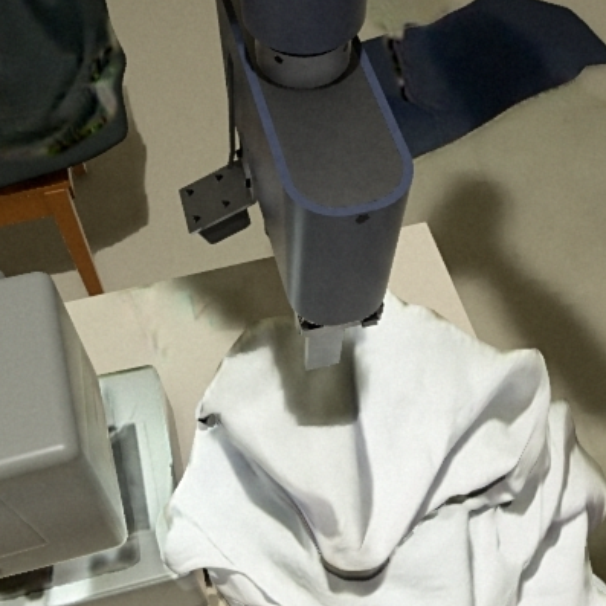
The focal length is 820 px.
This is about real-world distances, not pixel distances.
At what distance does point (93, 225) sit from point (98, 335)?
111.8cm

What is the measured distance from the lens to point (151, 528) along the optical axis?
0.541 meters

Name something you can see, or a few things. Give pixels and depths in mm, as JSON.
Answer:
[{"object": "navy cloth", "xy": [444, 90], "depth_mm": 1905}]

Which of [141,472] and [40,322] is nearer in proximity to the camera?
[40,322]

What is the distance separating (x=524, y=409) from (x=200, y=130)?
4.949ft

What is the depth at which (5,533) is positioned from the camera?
1.344 ft

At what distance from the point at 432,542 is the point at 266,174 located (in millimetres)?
295

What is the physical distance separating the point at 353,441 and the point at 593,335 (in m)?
1.275

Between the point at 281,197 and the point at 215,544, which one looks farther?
the point at 215,544

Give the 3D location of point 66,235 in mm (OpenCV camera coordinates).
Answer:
(-409, -117, 1401)

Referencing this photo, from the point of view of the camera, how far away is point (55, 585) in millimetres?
522

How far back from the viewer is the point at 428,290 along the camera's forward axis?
0.741 m

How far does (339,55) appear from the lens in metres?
0.308

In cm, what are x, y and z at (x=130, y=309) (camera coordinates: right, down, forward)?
(-15.5, 0.5, 72.9)

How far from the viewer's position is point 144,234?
1768 mm

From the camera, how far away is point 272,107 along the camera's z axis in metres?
0.309

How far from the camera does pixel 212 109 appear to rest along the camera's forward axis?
6.421 ft

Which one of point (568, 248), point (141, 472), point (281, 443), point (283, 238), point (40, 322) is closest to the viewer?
point (283, 238)
